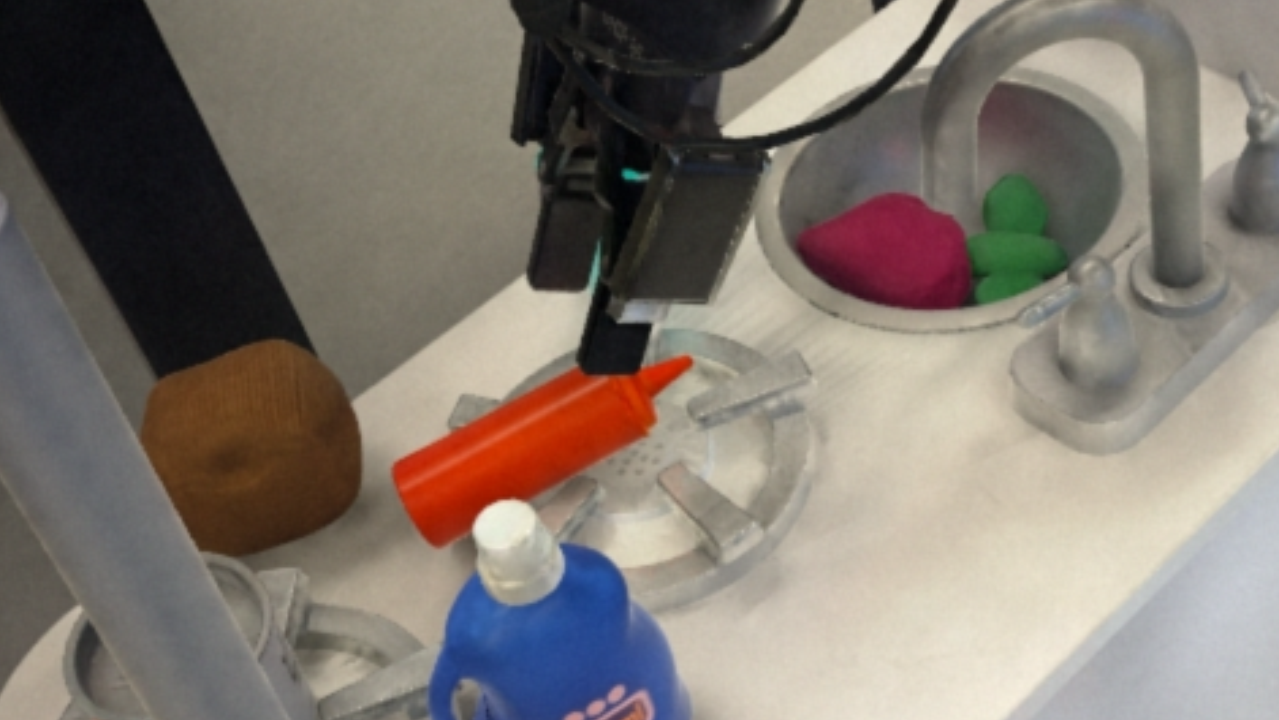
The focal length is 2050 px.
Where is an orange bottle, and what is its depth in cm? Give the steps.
Position in the image: (449, 487)
Endpoints: (407, 511), (689, 357)
Apparent size = √((689 − 407)² + (511 − 357)²) = 321 px
True size ≈ 11.3 cm
Distance from the camera = focal length × true size ÷ apparent size = 2050 × 11.3 ÷ 321 = 72.2 cm
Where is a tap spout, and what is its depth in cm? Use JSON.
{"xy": [1182, 186], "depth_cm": 72.9}
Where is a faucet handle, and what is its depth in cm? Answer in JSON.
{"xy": [1092, 305], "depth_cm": 72.5}
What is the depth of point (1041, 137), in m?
0.90
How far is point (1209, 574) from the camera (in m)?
0.76
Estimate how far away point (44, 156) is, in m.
0.94
